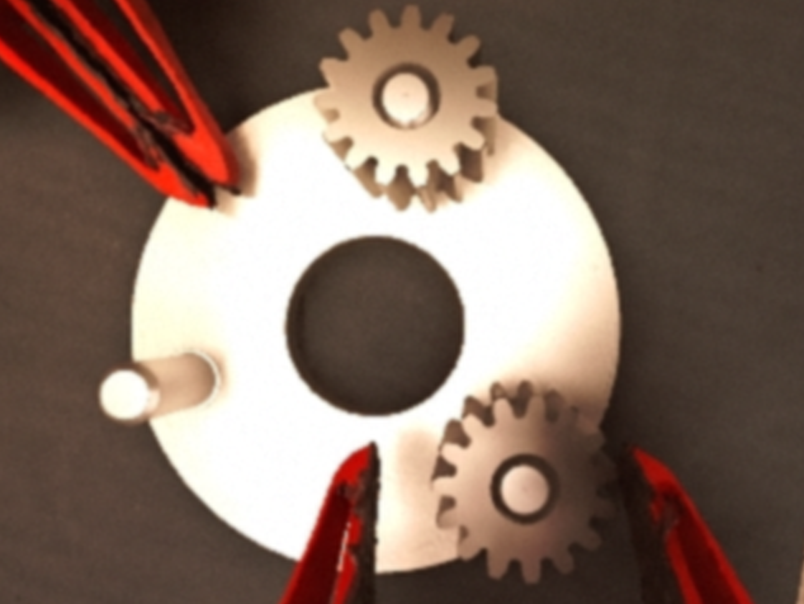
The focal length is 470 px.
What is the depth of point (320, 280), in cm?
13.9
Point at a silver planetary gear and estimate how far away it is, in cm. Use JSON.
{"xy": [467, 445], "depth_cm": 10.6}
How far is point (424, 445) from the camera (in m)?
0.13
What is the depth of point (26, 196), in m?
0.14
